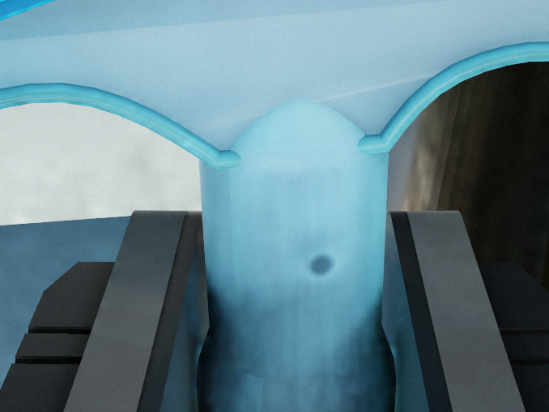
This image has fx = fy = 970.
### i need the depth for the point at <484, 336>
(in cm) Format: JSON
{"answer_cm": 7.3}

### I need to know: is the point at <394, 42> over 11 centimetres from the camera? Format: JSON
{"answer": false}

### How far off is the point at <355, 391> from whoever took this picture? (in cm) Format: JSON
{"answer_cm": 8.1}

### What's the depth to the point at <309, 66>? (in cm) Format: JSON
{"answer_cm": 6.9}

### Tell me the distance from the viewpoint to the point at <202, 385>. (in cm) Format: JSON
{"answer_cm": 8.5}

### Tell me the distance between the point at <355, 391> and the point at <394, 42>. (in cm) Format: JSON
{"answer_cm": 3.0}

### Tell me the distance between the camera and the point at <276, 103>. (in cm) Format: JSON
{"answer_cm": 7.0}

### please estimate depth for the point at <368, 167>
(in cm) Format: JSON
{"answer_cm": 7.3}

